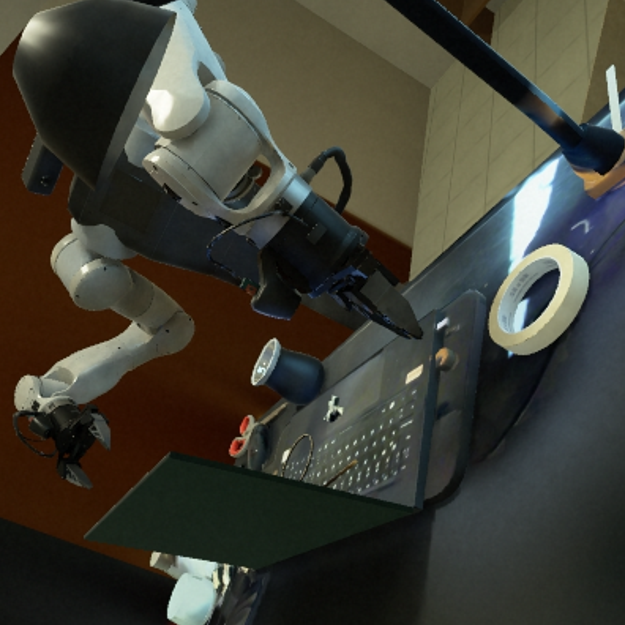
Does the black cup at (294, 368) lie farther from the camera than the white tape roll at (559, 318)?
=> Yes
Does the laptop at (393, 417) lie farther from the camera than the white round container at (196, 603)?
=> No
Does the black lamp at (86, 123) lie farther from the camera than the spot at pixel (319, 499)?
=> No
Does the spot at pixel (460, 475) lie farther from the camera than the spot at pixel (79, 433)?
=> No
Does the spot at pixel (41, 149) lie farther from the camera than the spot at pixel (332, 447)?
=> Yes
